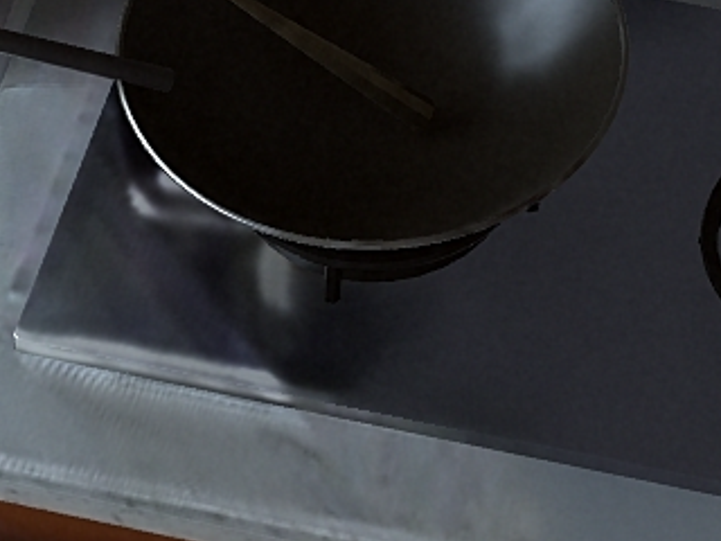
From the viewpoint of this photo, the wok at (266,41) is 4.58 m away.
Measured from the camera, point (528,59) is 4.56 m away.
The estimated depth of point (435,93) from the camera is 4.57 m.
